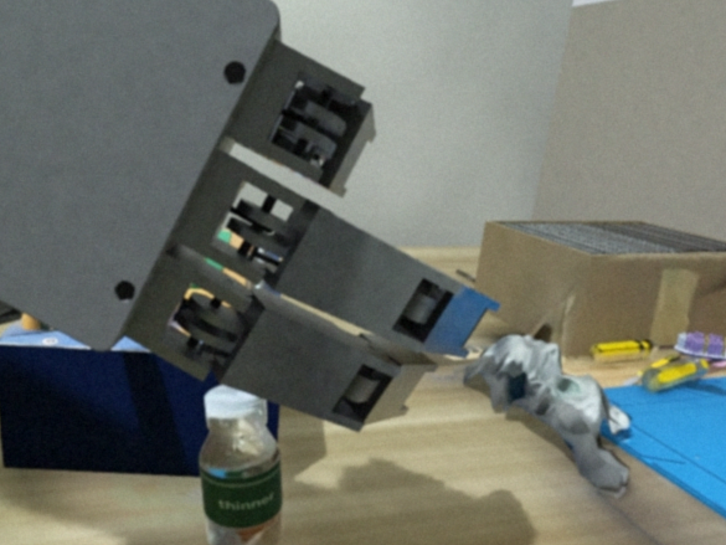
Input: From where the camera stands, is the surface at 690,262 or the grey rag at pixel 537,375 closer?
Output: grey rag at pixel 537,375
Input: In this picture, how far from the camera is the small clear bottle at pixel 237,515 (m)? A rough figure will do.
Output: 0.28
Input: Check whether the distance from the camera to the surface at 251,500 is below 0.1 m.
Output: no
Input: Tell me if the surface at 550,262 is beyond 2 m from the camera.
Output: no
